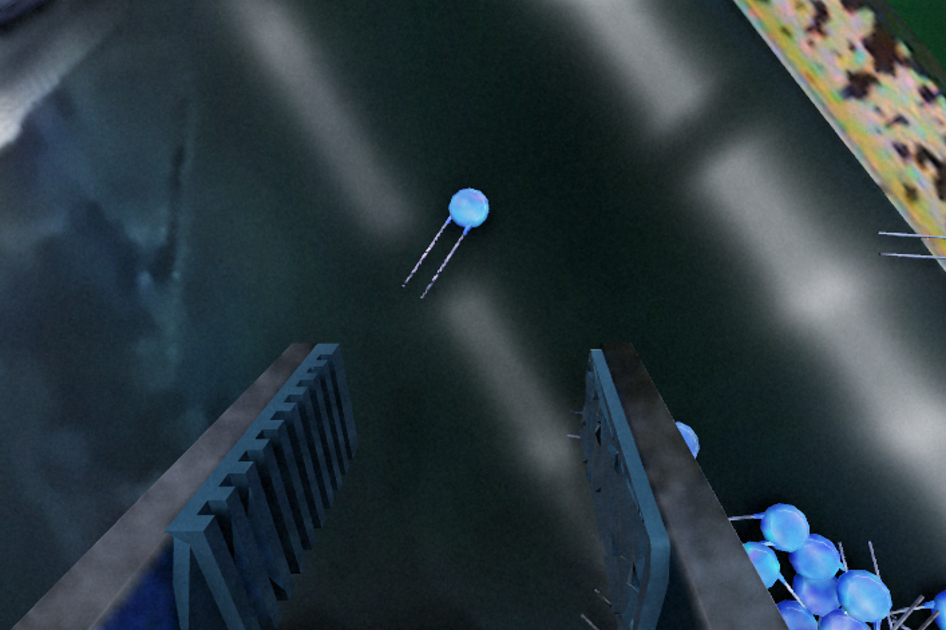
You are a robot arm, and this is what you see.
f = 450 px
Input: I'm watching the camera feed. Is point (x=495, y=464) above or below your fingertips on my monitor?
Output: Below
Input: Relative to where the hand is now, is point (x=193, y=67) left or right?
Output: Left
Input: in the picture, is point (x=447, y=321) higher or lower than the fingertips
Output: Higher
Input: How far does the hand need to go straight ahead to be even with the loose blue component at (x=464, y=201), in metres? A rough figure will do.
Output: 0.07 meters
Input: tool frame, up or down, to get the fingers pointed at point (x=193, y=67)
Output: Up
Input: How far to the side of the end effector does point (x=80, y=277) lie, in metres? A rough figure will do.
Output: 0.13 meters to the left
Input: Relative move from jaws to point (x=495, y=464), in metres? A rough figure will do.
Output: 0.00 meters to the right, then 0.05 meters down, then 0.03 meters forward
